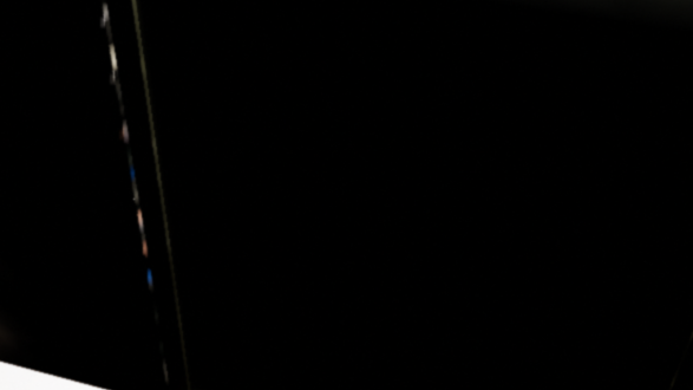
The range from the camera to point (691, 359) is 2.38 m.
From the viewpoint of this photo, point (285, 369) is 2.91 m away.
In this image, the depth of point (641, 213) is roughly 2.16 m.
